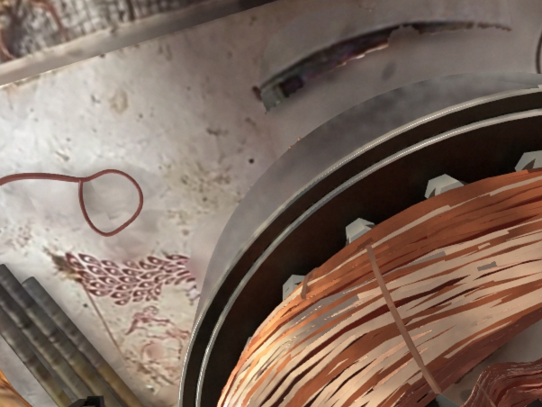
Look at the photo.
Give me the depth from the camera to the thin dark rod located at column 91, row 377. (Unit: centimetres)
14.1 centimetres
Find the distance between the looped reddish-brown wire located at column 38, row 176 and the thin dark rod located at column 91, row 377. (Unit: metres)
0.072 metres
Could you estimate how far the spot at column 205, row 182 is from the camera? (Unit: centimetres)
12.1 centimetres
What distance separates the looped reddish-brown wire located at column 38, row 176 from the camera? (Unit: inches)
4.6 inches
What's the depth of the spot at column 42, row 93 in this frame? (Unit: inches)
4.4 inches
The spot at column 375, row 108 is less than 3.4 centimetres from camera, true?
no
